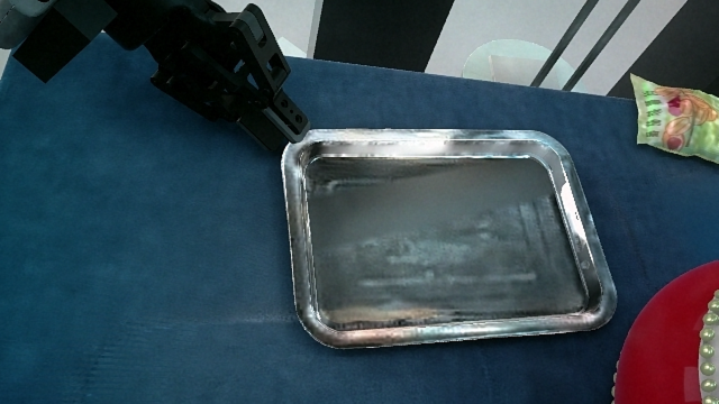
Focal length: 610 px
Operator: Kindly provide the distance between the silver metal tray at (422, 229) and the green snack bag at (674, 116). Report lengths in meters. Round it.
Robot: Around 0.28 m, point to point.
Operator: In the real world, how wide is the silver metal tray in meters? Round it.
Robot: Probably around 0.25 m.
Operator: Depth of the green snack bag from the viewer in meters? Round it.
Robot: The camera is 0.57 m from the green snack bag.
